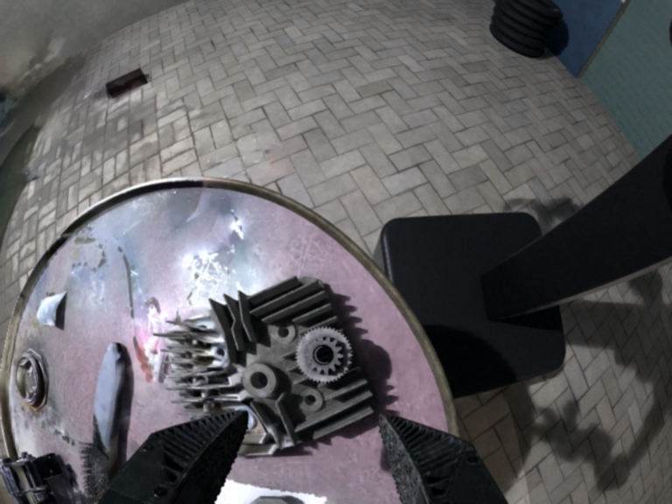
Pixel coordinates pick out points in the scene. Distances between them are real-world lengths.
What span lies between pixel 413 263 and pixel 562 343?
0.60 meters

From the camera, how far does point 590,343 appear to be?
1054 mm

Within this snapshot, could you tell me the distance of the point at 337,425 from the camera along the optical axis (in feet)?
0.65

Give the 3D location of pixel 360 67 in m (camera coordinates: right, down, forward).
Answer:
(0.152, -1.167, 1.663)

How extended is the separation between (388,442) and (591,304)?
5.355ft

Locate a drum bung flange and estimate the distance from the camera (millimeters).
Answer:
[42,395], 210 millimeters

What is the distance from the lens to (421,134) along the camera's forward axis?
4.795 feet

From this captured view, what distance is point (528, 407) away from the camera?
0.97 meters

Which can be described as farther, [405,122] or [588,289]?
[405,122]

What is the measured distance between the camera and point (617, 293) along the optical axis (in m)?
1.14

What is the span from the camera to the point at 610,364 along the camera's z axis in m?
1.00

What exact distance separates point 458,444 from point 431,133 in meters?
1.61

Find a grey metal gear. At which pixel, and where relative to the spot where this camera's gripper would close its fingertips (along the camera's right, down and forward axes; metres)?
[336, 371], offset (0.012, -0.001, 0.056)

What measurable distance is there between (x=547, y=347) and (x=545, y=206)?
2.863 feet

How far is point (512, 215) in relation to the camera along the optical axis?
36.85 inches

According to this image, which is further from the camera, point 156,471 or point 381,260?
point 381,260

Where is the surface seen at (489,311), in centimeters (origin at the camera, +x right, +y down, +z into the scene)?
(45.7, 17.9, 80.7)

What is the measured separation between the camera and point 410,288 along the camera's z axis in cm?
85.4

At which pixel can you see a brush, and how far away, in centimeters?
(108, 405), 20.7 centimeters

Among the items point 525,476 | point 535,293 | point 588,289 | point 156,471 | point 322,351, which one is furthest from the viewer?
point 525,476
